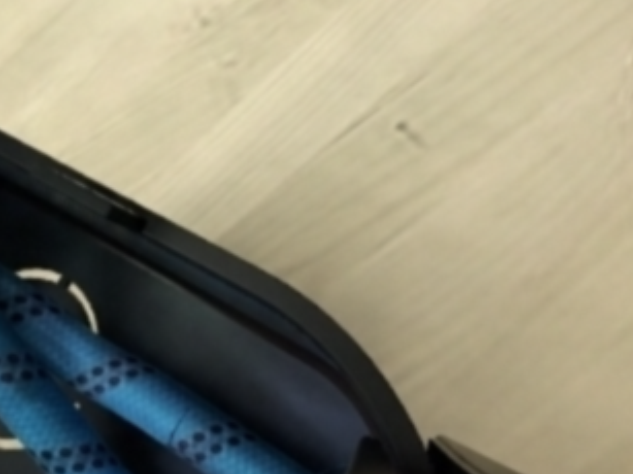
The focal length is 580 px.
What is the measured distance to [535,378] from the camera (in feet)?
0.529

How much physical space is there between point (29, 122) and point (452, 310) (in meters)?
0.209

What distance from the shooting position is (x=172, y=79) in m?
0.242

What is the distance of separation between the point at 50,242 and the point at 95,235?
0.045 ft

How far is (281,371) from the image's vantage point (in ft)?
0.445

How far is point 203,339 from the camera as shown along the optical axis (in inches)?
5.56

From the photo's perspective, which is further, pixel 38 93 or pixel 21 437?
pixel 38 93

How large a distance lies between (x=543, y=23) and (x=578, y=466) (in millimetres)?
135

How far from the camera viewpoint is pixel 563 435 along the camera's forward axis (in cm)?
15.5

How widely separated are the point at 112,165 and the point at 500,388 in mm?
172

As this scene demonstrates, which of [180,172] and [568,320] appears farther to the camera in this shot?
[180,172]

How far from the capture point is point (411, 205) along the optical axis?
0.617 ft

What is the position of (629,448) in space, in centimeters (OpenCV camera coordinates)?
(7.9, 5.3, 14.9)

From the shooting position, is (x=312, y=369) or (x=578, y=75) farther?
(x=578, y=75)

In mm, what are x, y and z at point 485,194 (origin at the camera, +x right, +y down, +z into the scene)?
(53, -13, 180)

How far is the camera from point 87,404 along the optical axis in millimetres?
144

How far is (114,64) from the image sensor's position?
0.257 metres

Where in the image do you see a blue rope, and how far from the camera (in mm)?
(1, 355), 119 mm
